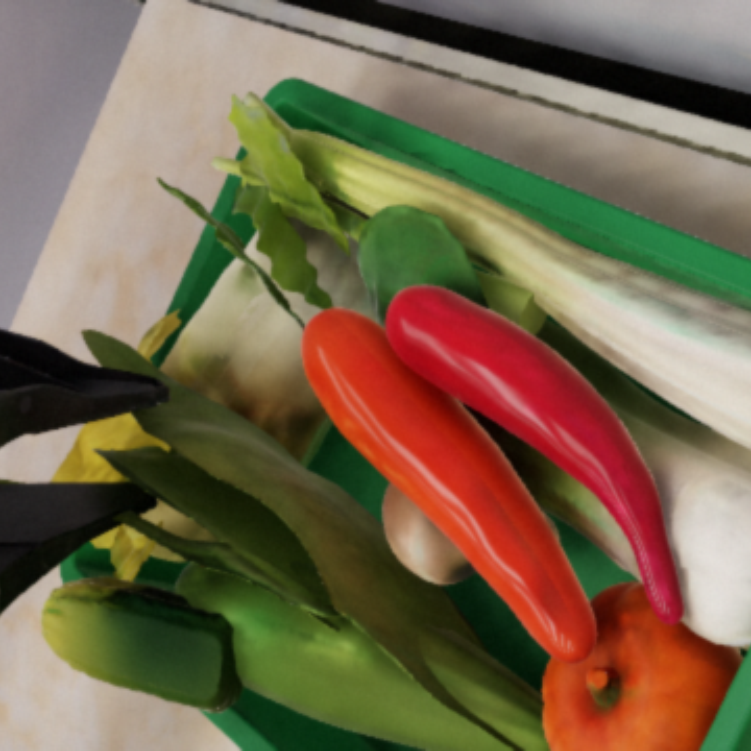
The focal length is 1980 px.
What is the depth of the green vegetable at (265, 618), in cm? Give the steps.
Actual span ~ 10.1 cm
Edges: (208, 711), (346, 492)
Span in pixels = sqrt((346 - 208)**2 + (711 - 492)**2) = 259 px
Depth = focal length * actual span / span in pixels = 1980 * 10.1 / 259 = 77.2 cm
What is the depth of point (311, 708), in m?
0.744
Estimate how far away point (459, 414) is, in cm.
70.2
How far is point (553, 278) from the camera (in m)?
0.701
